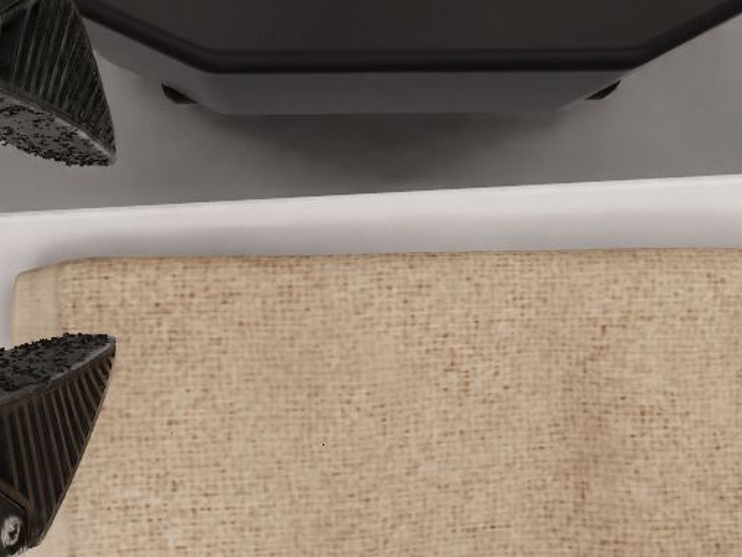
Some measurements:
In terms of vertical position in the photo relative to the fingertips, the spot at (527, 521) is further down.
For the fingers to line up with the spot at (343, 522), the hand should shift 1.7 inches to the right.
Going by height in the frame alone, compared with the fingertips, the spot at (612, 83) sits higher.
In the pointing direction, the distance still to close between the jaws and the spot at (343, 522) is 2.1 inches.
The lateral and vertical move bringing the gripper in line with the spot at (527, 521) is 3.6 inches to the right and 2.9 inches down.
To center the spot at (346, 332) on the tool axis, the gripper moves 1.8 inches to the right and 0.8 inches down.
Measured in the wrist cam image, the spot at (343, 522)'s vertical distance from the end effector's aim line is 2.8 inches down.
